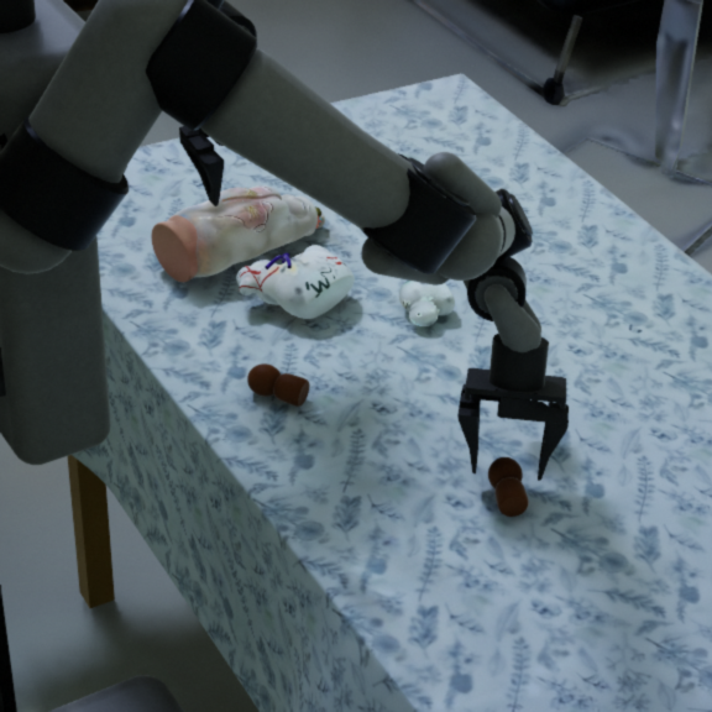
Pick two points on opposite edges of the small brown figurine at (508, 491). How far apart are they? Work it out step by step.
Physical span ≈ 6.5 cm
Endpoints: (500, 457), (515, 516)
Span in pixels = √((515 − 500)² + (516 − 457)²) = 61 px
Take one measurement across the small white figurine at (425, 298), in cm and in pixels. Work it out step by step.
Physical span ≈ 5.6 cm
Endpoints: (407, 310), (447, 285)
Span in pixels = √((447 − 407)² + (310 − 285)²) = 47 px
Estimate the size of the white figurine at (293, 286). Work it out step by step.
Physical span ≈ 11.0 cm
Endpoints: (259, 296), (350, 271)
Span in pixels = √((350 − 259)² + (296 − 271)²) = 94 px
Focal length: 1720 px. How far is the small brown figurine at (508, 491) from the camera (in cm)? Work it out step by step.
Depth = focal length × physical span / span in pixels = 1720 × 6.5 / 61 = 183.3 cm
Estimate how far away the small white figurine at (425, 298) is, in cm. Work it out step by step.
Depth = focal length × physical span / span in pixels = 1720 × 5.6 / 47 = 204.9 cm
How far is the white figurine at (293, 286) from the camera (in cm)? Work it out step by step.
Depth = focal length × physical span / span in pixels = 1720 × 11.0 / 94 = 201.3 cm
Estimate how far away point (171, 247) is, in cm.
202.7
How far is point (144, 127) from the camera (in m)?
1.317
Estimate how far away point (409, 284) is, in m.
2.018
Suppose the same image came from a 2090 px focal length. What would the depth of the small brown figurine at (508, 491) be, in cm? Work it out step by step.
Depth = focal length × physical span / span in pixels = 2090 × 6.5 / 61 = 222.7 cm
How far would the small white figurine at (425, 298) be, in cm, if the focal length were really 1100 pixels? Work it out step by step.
Depth = focal length × physical span / span in pixels = 1100 × 5.6 / 47 = 131.1 cm
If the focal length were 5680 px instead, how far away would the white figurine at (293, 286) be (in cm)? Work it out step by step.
Depth = focal length × physical span / span in pixels = 5680 × 11.0 / 94 = 664.7 cm
